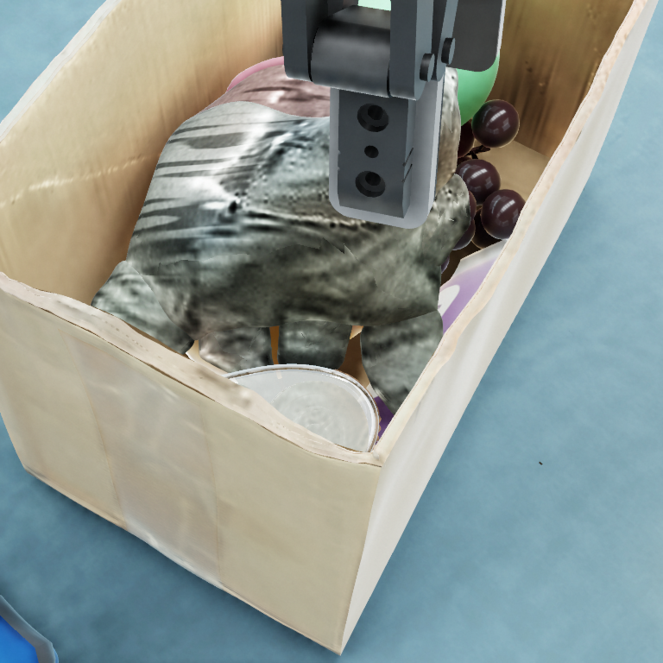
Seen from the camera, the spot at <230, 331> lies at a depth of 16.8 in.
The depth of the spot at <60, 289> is 16.4 in.
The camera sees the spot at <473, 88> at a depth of 18.2 in.
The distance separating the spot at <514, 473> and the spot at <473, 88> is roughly 5.5 in.
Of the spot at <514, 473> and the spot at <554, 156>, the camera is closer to the spot at <554, 156>.
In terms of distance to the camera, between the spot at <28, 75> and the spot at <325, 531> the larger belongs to the spot at <28, 75>.
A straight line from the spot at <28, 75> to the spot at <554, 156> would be 11.5 in long.
